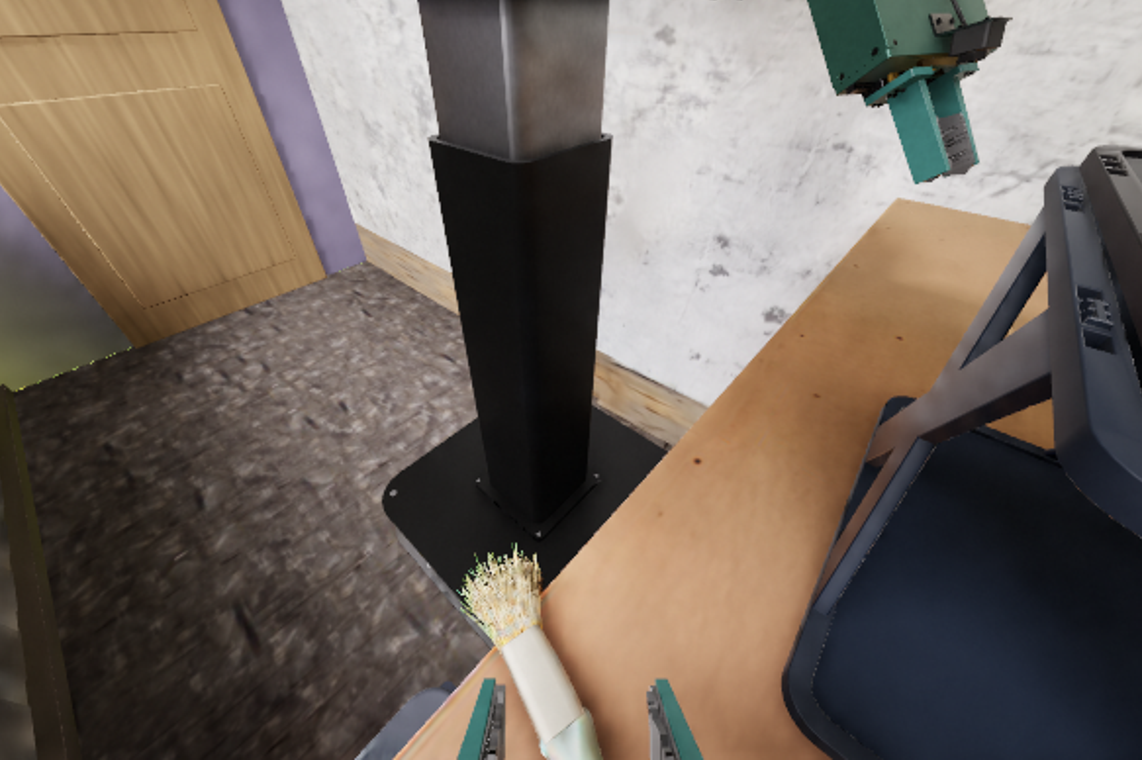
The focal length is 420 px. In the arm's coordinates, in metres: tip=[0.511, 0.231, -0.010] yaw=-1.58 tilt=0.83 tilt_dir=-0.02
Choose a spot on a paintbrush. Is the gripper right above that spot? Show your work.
Paintbrush: pixel (508, 592)
Going straight down, the gripper lands at: (572, 744)
Gap right in the picture ≈ -0.030 m
Gap up in the picture ≈ 0.055 m
Picture right, in the arm's axes = (cos(yaw), sin(yaw)) = (cos(-1.58), sin(-1.58)) = (-0.009, -1.000)
Picture up, in the arm's axes = (-sin(yaw), cos(yaw)) = (1.000, -0.009)
Move = gap right × picture right + gap up × picture up = -0.030 × (-0.009, -1.000) + 0.055 × (1.000, -0.009) = (0.055, 0.030) m
New position = tip + move = (0.511, 0.231) + (0.055, 0.030) = (0.566, 0.261) m
Length of the move = √(0.055² + 0.030²) = 0.063 m
Lined up (within 0.02 m)? 0.063 ≥ 0.02, so no
